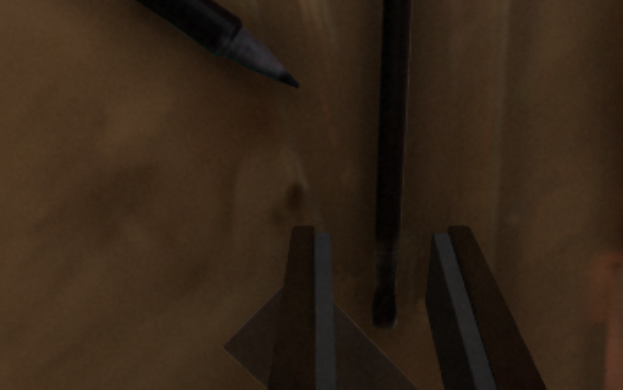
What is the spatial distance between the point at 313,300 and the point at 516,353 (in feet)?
0.11

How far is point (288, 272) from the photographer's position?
11.9 cm

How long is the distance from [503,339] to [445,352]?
16 mm

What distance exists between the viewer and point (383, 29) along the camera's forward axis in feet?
0.42

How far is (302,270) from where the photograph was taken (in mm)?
120

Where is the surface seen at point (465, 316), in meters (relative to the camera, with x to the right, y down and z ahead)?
(0.025, 0.020, 0.110)

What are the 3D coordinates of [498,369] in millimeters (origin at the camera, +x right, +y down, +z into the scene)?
(27, 25, 99)

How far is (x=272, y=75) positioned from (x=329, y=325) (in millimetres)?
50

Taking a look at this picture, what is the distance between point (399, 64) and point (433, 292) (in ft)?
0.14

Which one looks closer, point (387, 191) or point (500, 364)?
point (500, 364)

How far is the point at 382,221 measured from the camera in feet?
0.47

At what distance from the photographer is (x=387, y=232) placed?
143 millimetres

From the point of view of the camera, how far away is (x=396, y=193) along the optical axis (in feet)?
0.46

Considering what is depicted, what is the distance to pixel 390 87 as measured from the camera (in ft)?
0.43

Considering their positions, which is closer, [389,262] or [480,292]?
[480,292]

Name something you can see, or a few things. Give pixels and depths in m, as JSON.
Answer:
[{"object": "thin dark rod", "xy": [389, 256], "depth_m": 0.145}]

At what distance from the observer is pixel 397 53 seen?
0.13 meters
